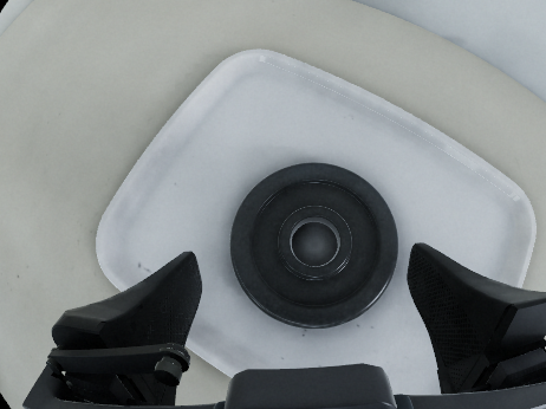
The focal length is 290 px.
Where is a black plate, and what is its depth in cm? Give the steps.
Position in the image: (259, 234)
Edge pixels: (229, 245), (397, 245)
Size in the image = 397 - 229 = 168 px
Actual size ≈ 9.0 cm
Distance from the camera = focal length · actual size / size in the image = 290 · 9.0 / 168 = 15.5 cm
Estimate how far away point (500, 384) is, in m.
0.056
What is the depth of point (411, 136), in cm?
18.1
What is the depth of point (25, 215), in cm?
16.6
